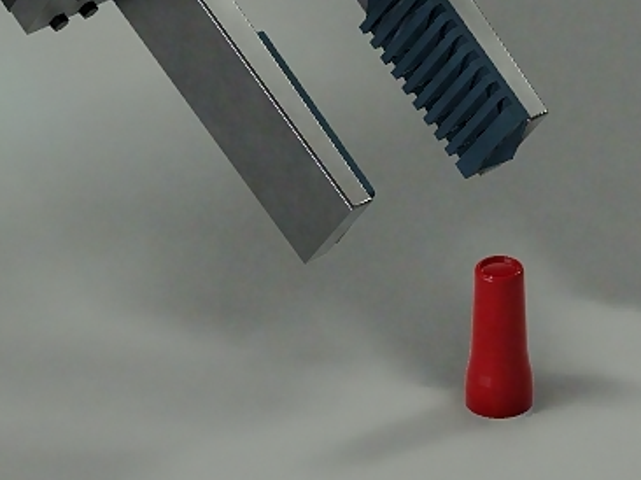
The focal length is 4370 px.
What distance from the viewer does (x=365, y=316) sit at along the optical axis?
934 mm

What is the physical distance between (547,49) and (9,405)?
199mm

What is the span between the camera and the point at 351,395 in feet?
2.97

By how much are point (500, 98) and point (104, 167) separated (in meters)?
0.13

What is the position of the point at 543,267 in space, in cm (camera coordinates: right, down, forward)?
(4.9, 0.6, 95.1)

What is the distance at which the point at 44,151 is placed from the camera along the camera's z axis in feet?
3.29

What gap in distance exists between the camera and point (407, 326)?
3.051 ft

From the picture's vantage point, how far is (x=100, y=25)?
41.69 inches

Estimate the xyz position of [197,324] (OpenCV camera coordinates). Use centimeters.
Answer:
(-2.6, 1.8, 93.2)

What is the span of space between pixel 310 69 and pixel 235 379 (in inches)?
5.64

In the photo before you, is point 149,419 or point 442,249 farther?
point 442,249

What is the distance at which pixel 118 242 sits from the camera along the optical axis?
3.164ft

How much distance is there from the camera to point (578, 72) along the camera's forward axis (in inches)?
40.64

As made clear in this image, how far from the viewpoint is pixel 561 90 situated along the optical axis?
1.02m

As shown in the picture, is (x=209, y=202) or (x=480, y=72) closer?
(x=480, y=72)

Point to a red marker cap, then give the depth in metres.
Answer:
[505, 344], 0.890 metres

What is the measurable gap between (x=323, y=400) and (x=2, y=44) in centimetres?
18.4
